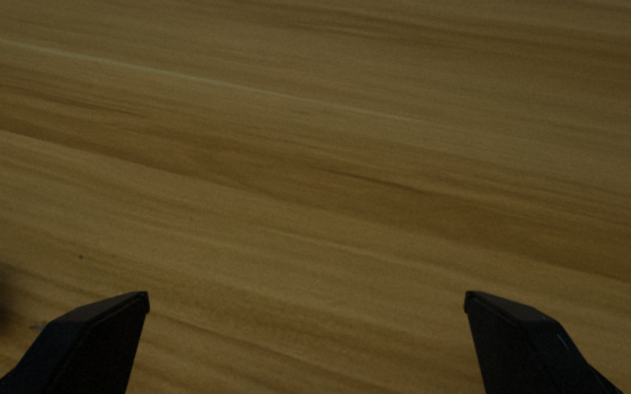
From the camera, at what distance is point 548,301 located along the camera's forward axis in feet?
0.74

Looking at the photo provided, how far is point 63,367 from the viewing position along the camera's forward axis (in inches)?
3.44

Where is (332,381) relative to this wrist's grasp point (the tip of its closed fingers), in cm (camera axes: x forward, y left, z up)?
(7.2, -0.9, -4.5)

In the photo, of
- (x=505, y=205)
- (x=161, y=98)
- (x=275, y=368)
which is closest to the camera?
(x=275, y=368)

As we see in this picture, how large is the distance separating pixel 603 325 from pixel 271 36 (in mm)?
290

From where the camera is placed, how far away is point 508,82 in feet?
1.14

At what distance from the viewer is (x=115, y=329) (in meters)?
0.11

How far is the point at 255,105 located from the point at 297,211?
0.10 metres

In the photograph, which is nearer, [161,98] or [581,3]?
[161,98]

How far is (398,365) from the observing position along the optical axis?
205 millimetres

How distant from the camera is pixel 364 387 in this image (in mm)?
199

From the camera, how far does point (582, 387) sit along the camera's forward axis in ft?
0.27

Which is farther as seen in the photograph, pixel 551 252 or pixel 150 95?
pixel 150 95

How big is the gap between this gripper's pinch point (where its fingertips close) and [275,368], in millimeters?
88

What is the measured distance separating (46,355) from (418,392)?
0.474 ft

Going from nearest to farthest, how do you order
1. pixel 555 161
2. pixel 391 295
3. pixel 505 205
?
pixel 391 295 → pixel 505 205 → pixel 555 161

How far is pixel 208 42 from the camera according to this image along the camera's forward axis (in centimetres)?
38.8

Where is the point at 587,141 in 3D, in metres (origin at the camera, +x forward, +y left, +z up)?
(0.302, -0.156, 0.032)

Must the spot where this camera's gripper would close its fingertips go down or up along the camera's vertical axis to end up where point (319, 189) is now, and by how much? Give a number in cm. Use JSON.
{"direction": "up", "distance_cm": 2.9}

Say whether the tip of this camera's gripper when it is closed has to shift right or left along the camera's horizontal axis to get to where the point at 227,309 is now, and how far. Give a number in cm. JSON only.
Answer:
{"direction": "left", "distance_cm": 3.5}

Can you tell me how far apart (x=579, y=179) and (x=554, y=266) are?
66 millimetres

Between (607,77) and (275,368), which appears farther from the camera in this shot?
(607,77)

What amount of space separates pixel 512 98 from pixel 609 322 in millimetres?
163

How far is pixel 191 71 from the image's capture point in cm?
36.0

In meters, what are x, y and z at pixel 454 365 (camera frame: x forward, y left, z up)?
(0.205, -0.054, -0.066)

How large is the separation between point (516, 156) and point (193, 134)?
185 millimetres

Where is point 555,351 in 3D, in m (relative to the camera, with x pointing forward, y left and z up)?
(0.090, -0.041, -0.026)
